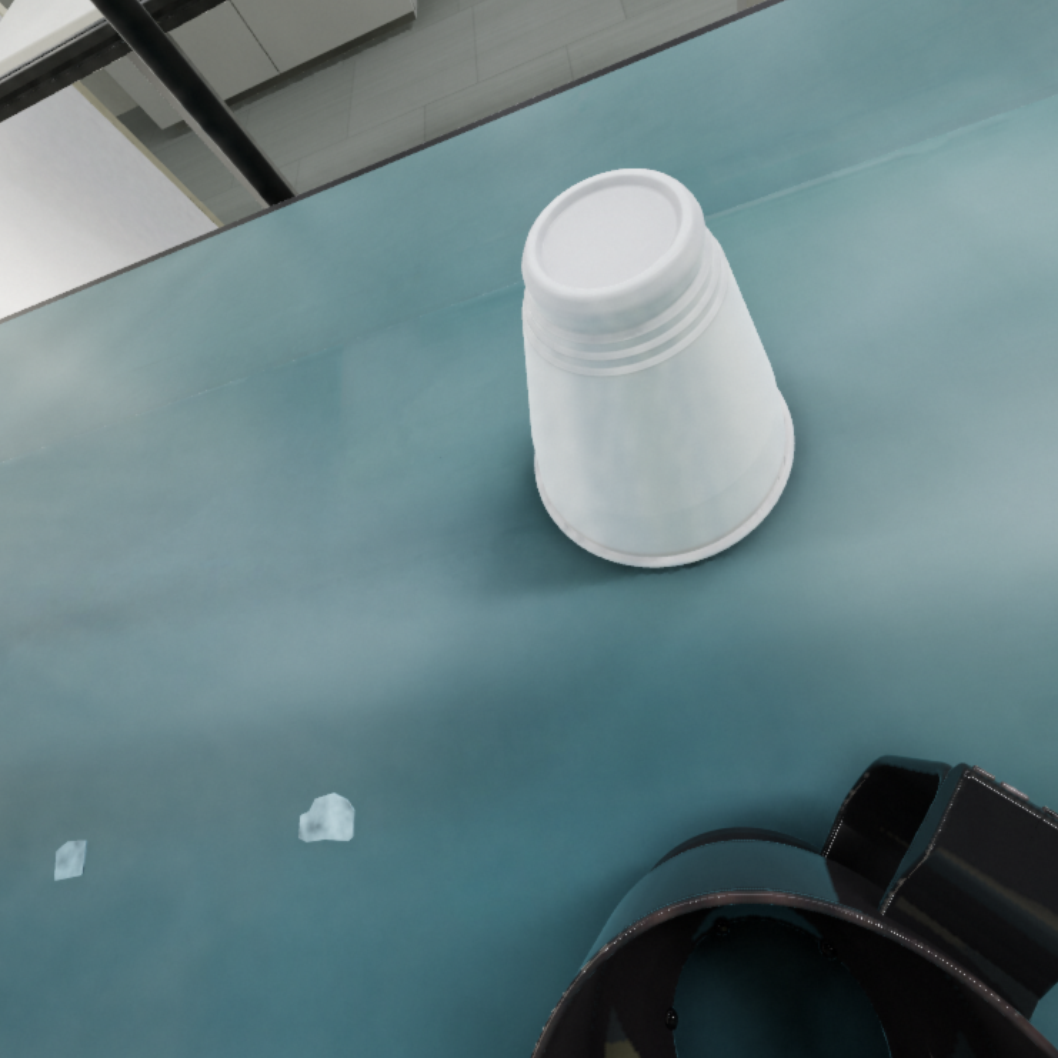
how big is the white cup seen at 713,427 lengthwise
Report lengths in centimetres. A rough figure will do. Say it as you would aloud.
Ten centimetres.
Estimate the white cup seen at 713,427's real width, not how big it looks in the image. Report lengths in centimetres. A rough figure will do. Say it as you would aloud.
Five centimetres.
